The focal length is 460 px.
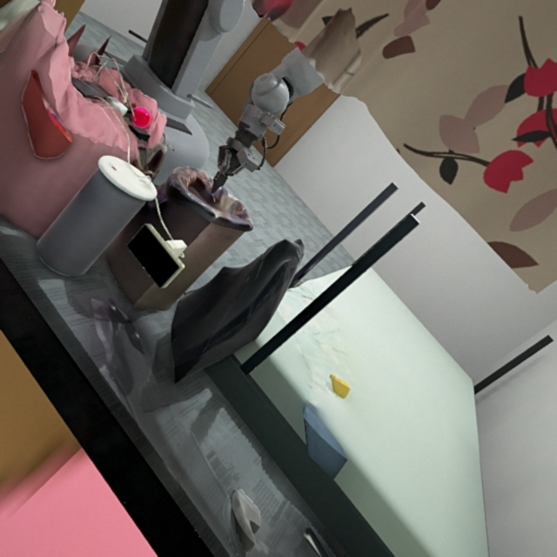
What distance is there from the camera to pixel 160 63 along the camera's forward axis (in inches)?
63.83

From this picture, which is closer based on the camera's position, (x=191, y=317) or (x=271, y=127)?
(x=271, y=127)

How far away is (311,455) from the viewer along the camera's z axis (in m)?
1.178

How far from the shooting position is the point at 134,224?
3.953ft

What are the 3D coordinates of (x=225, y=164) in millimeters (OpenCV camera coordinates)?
(-137, -296, 1205)

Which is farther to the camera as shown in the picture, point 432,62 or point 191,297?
point 191,297

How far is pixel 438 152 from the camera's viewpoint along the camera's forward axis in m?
0.796

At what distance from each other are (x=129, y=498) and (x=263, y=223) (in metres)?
1.869

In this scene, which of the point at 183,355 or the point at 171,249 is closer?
the point at 171,249

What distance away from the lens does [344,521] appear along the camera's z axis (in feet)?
3.816

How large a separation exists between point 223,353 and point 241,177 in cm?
187.8

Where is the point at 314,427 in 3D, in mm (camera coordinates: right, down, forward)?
(91, 376, 1166)

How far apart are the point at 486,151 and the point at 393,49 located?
9.94 inches

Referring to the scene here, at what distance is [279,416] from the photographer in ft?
3.954

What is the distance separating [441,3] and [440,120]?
0.200 metres

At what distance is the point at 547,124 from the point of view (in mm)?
691

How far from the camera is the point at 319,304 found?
1129mm
